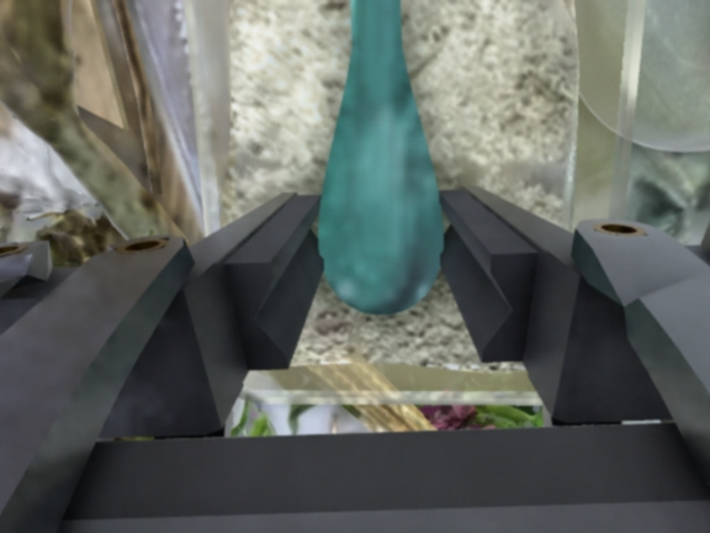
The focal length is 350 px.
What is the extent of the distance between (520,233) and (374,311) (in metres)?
0.057

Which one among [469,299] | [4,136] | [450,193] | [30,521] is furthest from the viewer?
[4,136]

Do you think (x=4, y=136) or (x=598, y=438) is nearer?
(x=598, y=438)

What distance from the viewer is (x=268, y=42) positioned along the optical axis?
11.4cm

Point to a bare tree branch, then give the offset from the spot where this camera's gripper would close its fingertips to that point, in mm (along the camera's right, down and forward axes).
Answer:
(36, 98), offset (-97, -35, -4)

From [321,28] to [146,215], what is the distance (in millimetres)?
86

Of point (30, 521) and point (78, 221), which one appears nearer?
point (30, 521)

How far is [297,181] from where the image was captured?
0.119 metres

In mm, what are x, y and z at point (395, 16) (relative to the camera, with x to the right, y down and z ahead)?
(12, -71, 99)

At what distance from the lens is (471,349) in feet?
0.410

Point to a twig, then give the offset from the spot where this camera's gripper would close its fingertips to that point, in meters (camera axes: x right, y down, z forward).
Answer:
(133, 58), offset (-0.102, -0.075, 0.046)

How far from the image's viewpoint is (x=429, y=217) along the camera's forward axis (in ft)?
0.352

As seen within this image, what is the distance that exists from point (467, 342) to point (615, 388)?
78mm

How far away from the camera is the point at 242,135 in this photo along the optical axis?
0.397 feet

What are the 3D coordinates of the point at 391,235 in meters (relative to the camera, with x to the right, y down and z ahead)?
(0.012, -0.010, 0.112)

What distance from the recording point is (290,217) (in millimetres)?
83

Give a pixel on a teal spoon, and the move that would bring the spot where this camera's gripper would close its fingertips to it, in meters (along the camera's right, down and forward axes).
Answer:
[366, 188], offset (-0.004, -0.012, 0.000)

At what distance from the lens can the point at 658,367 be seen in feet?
0.077

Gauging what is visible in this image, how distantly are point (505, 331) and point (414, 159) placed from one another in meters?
0.064

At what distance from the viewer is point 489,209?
0.078 meters
